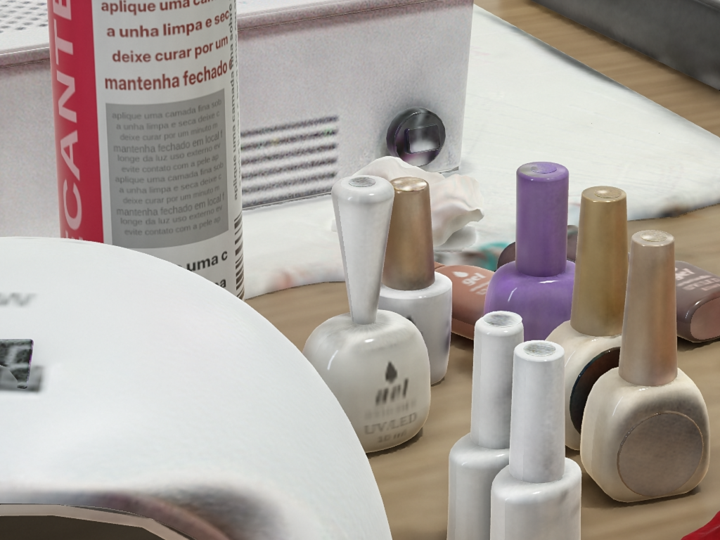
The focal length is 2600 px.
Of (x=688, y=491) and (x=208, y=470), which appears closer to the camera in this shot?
(x=208, y=470)

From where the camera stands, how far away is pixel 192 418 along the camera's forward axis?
2.102 ft

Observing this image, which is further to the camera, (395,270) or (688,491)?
(395,270)

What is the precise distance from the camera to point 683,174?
1.004m

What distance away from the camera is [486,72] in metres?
1.122

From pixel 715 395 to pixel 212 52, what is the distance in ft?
0.643

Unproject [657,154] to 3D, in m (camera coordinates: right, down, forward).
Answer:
(0.118, -0.046, 1.026)

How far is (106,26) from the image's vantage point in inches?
31.23

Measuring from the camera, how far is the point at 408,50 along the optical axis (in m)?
0.978

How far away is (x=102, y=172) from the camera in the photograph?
81.3cm

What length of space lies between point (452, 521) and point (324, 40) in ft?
0.901

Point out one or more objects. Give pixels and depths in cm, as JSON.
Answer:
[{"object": "large white polish bottle", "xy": [366, 385], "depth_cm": 78.9}, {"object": "cream polish bottle", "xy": [646, 458], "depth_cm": 76.3}]

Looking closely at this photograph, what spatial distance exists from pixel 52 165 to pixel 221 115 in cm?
12.9

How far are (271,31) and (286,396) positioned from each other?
0.996 ft

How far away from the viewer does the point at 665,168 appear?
1.011 meters

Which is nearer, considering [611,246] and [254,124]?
[611,246]

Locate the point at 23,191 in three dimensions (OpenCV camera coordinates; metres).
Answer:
(-0.120, -0.028, 0.927)

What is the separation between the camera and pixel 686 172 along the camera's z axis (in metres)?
1.006
